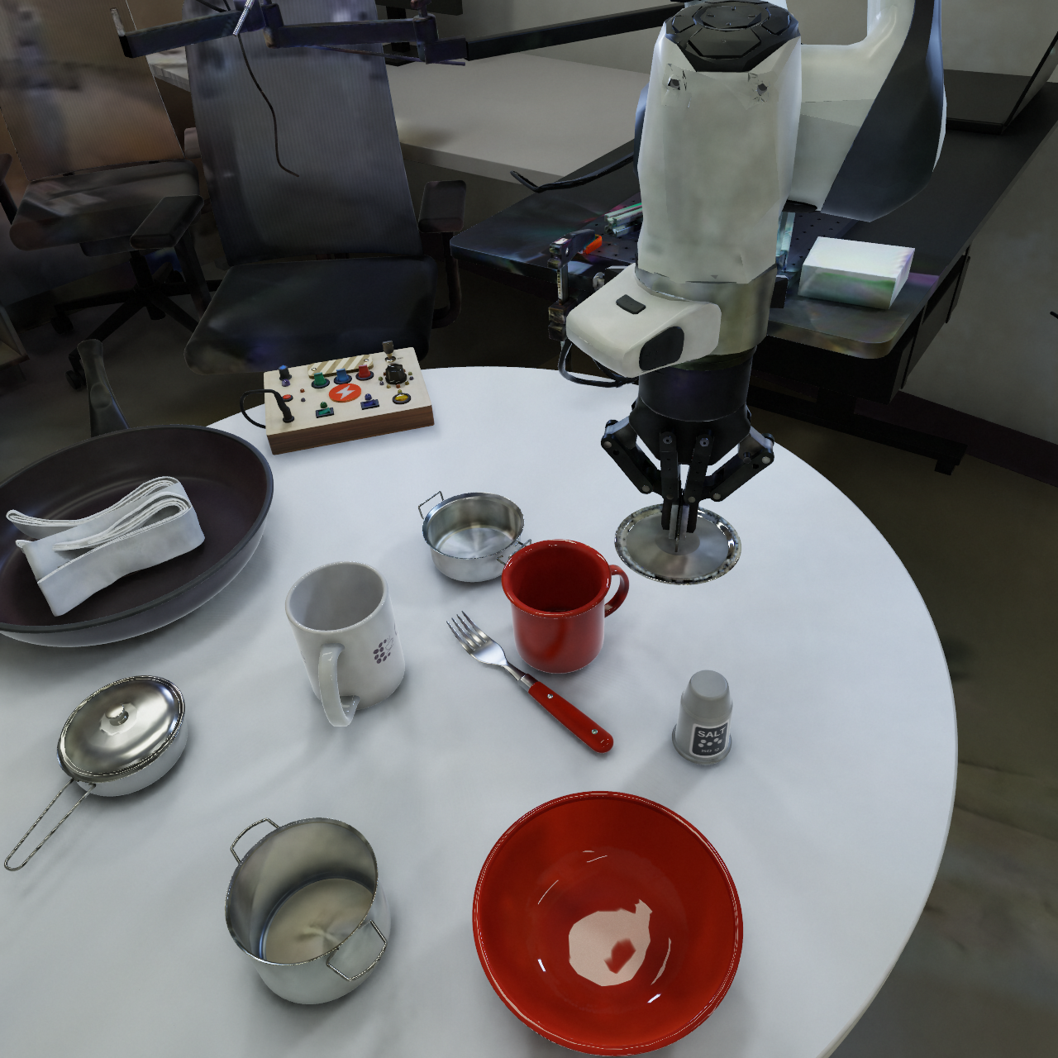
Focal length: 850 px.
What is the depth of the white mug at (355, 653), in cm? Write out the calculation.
True size: about 12.4 cm
Edge pixels: (324, 564), (374, 705)
Apparent size = sqrt((374 - 324)^2 + (705 - 564)^2) = 150 px
Depth = focal length * true size / apparent size = 850 * 12.4 / 150 = 70.3 cm
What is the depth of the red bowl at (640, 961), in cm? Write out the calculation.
True size: about 16.3 cm
Edge pixels: (472, 923), (743, 923)
Apparent size = 743 - 472 = 271 px
Depth = focal length * true size / apparent size = 850 * 16.3 / 271 = 51.1 cm
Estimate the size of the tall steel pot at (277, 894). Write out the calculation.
True size: about 10.2 cm
Edge pixels: (224, 910), (389, 910)
Apparent size = 389 - 224 = 165 px
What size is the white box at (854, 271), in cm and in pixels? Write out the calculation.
True size: about 12.7 cm
Edge pixels: (803, 263), (906, 280)
Apparent size = sqrt((906 - 803)^2 + (280 - 263)^2) = 104 px
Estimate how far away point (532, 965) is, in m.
0.538
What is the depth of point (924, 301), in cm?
98.7
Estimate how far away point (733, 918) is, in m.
0.511
